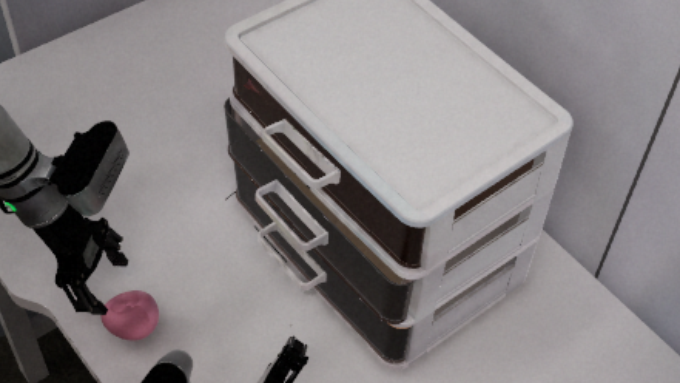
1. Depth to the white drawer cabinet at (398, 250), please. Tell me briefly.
1069 mm from the camera.
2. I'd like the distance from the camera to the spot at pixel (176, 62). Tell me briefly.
Around 1541 mm.
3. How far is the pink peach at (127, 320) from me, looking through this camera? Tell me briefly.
The depth is 1204 mm.
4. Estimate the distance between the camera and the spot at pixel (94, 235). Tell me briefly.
It's 1156 mm away.
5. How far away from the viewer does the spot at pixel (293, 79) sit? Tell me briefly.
Depth: 1122 mm.
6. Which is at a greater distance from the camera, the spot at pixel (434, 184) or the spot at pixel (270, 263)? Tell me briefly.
The more distant is the spot at pixel (270, 263).
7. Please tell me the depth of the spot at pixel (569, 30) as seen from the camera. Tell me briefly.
I'd estimate 1157 mm.
